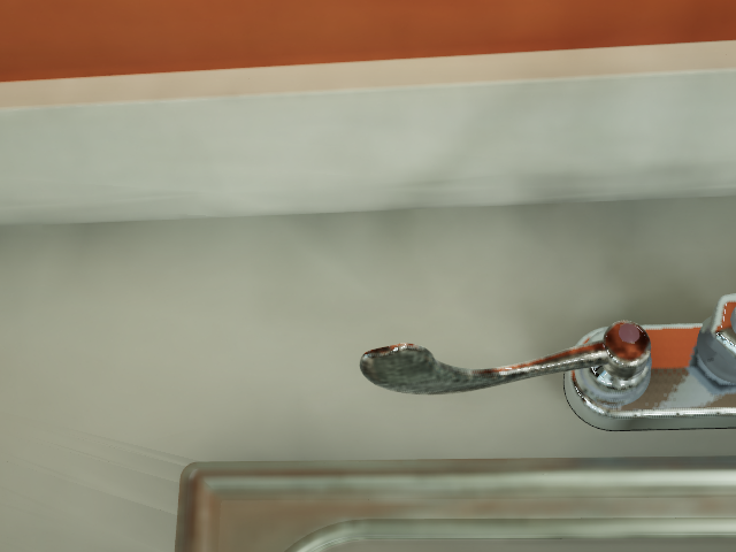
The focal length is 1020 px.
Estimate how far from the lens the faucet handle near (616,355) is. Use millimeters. 389 mm
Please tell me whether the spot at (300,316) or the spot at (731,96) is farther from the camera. the spot at (300,316)
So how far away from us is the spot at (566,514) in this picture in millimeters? 432 mm
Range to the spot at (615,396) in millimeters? 420 mm
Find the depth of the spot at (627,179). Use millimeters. 468 mm
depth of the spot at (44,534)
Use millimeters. 451 mm
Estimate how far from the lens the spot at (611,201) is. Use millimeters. 487 mm
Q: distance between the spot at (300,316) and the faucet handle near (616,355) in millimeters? 155 mm
